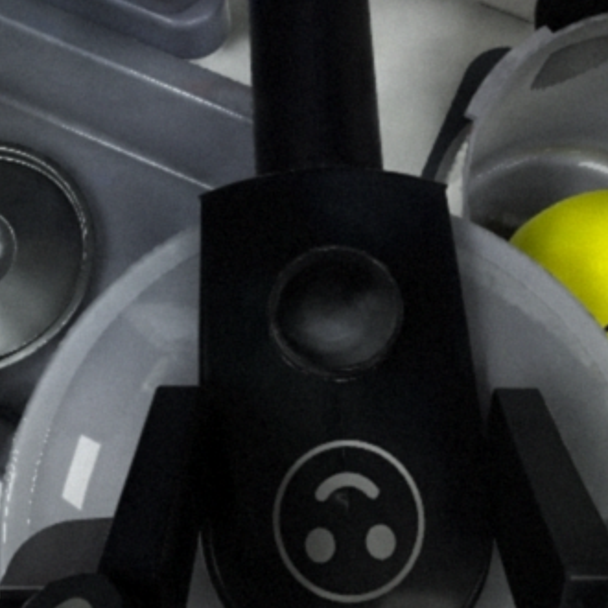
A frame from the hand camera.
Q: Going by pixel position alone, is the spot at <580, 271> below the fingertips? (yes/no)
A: No.
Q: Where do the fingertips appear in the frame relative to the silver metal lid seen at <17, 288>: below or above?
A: Below.
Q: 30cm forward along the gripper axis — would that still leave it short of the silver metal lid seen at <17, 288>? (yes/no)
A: No.
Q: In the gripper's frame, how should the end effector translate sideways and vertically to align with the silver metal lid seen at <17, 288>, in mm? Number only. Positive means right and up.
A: [-144, -69]
